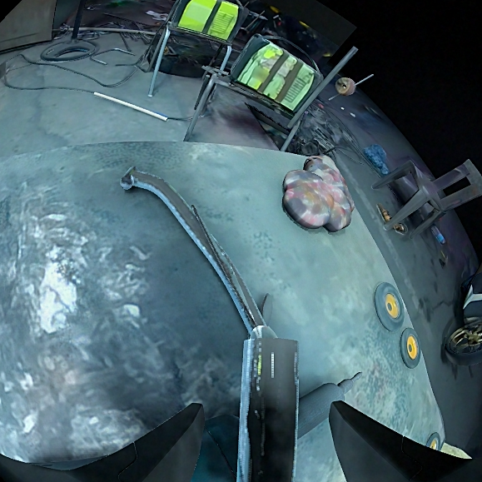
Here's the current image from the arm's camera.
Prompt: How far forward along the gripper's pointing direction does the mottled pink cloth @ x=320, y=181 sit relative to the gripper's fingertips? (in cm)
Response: 29.8 cm

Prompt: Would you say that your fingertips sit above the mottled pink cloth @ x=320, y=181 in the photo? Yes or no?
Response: no

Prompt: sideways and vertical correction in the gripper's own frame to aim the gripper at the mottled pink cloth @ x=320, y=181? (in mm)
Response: right by 97 mm, up by 170 mm

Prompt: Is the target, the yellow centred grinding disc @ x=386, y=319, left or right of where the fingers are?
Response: right

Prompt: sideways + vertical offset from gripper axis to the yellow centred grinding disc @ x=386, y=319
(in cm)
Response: right by 21.9 cm, down by 6.2 cm

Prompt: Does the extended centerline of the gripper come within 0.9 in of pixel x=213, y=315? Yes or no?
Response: no

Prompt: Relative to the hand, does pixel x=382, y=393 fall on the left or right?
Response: right

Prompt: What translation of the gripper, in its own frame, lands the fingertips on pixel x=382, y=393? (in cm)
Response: right by 19.6 cm, down by 17.1 cm, forward by 21.8 cm

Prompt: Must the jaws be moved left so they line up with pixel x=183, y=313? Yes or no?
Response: yes

